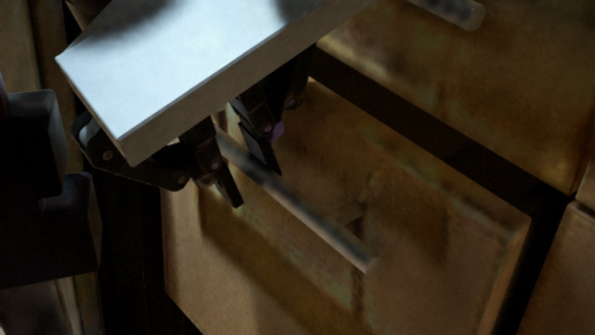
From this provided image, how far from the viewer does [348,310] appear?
420 millimetres

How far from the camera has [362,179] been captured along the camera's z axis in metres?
0.367

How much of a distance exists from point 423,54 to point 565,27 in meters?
0.081

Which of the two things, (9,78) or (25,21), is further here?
(9,78)

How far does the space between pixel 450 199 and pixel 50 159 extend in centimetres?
21.1

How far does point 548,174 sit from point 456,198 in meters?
0.045

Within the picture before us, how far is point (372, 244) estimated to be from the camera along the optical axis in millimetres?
379

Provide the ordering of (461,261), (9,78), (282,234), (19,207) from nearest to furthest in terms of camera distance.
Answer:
(19,207), (461,261), (282,234), (9,78)

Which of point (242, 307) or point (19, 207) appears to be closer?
point (19, 207)

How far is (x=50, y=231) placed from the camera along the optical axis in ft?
0.536

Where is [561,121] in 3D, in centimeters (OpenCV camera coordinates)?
(11.6, -2.0, 31.0)

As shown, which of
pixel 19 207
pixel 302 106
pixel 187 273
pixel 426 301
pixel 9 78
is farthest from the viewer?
pixel 187 273

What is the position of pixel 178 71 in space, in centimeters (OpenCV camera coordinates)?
(-3.5, -2.8, 20.6)

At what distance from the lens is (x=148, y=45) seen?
0.210 meters

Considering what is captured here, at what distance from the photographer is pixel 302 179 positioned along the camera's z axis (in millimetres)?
410

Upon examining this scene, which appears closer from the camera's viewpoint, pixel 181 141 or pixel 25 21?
pixel 181 141

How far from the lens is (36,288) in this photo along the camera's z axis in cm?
17.8

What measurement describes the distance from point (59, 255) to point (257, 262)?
324mm

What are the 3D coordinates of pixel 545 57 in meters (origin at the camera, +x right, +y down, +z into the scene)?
(0.108, -0.048, 0.305)

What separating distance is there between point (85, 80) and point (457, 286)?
21.0cm

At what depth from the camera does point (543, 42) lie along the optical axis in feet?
0.995

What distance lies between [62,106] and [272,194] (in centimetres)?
19.6

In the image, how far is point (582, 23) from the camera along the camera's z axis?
0.287 m
